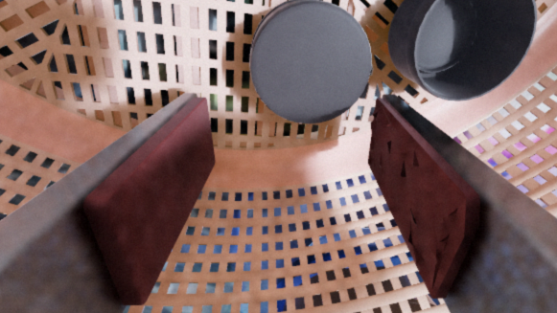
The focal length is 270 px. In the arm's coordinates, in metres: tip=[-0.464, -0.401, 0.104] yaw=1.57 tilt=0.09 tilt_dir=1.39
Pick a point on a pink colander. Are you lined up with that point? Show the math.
Pink colander: at (21, 107)
Spot straight below the gripper: (285, 97)
Gap right in the picture ≈ -0.082 m
Gap up in the picture ≈ 0.004 m
Picture right, in the arm's axes = (cos(yaw), sin(yaw)) = (cos(1.57), sin(1.57)) = (0.001, 1.000)
Picture up, in the arm's axes = (-sin(yaw), cos(yaw)) = (-1.000, 0.001)
Move = gap right · picture right + gap up · picture up = -0.082 · (0.001, 1.000) + 0.004 · (-1.000, 0.001) = (-0.004, -0.082) m
Target = tip + move = (-0.464, -0.401) + (-0.004, -0.082) = (-0.468, -0.483) m
Length of the move = √((-0.004)² + (-0.082)²) = 0.082 m
Lined up (within 0.02 m)? 0.082 ≥ 0.02, so no
